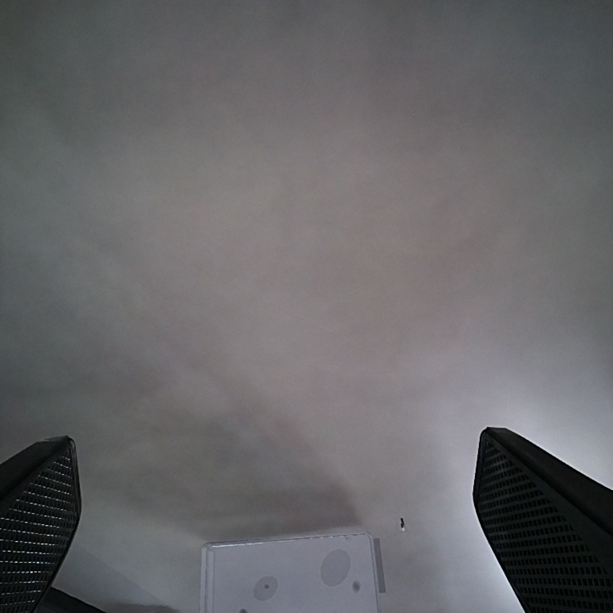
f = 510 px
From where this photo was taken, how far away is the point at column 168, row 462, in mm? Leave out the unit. 243
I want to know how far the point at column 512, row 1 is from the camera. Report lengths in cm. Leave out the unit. 12.8
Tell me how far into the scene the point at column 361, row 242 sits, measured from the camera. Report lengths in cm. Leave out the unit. 17.0
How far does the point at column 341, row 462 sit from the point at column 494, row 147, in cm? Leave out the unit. 16.1
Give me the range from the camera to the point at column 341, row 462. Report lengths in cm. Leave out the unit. 24.7
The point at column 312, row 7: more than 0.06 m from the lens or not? yes
